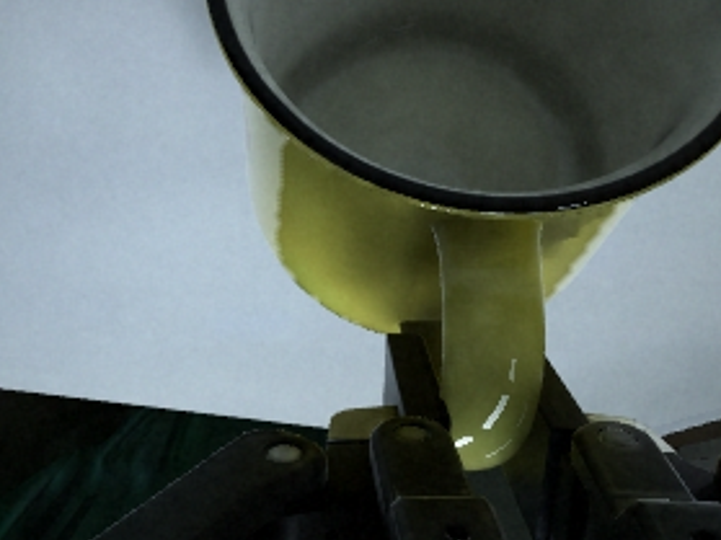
**Question:** Camera-to-point at (606, 337) range, in centimetres?
**Answer:** 46.8 cm

**Question:** Tell me the distance from the viewpoint to the point at (440, 6). I need it in centimetres.
**Answer:** 22.6 cm

**Question:** Depth estimate for the point at (208, 169), please. I need it in centimetres.
**Answer:** 30.6 cm

